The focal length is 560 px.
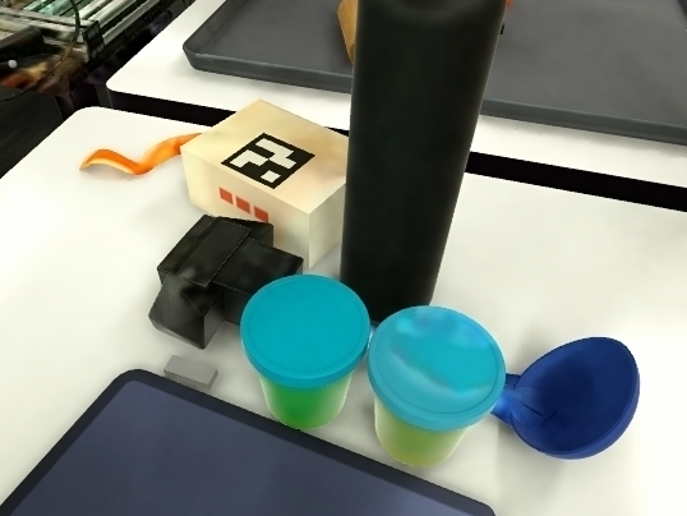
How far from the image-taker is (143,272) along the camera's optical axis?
429 millimetres

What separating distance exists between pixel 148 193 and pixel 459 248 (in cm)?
27.7

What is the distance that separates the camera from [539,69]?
0.664 metres

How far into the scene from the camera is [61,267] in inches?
16.85

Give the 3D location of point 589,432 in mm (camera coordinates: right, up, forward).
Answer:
(142, -101, 329)

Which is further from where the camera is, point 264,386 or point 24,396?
point 24,396

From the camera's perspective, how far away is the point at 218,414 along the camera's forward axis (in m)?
0.340

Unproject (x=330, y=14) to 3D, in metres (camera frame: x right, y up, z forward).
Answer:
(-0.018, 0.329, 0.751)

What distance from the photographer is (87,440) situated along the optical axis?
0.323 meters

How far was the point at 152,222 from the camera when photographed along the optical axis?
46.8 cm

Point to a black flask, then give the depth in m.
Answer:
(433, 3), 0.243 m

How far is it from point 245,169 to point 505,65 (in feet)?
1.286

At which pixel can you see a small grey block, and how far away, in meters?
(207, 379), 0.358 meters

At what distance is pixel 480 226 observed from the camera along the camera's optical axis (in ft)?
1.589

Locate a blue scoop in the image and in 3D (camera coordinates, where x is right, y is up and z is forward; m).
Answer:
(566, 409), at (0.138, -0.094, 0.352)

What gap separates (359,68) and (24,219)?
0.339m

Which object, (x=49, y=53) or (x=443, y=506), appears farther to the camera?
(x=49, y=53)

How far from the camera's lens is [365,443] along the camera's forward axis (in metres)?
0.341

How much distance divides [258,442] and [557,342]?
0.221m

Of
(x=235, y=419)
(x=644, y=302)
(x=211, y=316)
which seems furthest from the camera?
(x=644, y=302)
